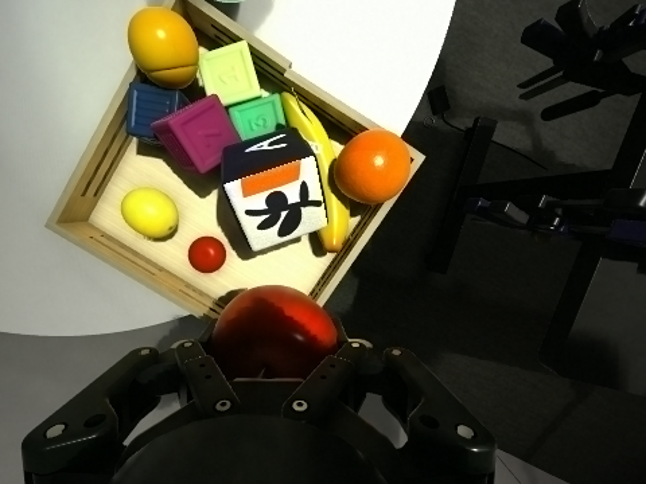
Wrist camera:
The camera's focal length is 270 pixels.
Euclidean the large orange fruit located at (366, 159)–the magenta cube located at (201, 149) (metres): 0.149
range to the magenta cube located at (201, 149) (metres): 0.232
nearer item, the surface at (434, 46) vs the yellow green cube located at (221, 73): yellow green cube located at (221, 73)
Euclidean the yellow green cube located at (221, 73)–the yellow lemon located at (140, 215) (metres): 0.165
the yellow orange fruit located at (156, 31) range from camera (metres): 0.208
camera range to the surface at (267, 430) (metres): 0.052
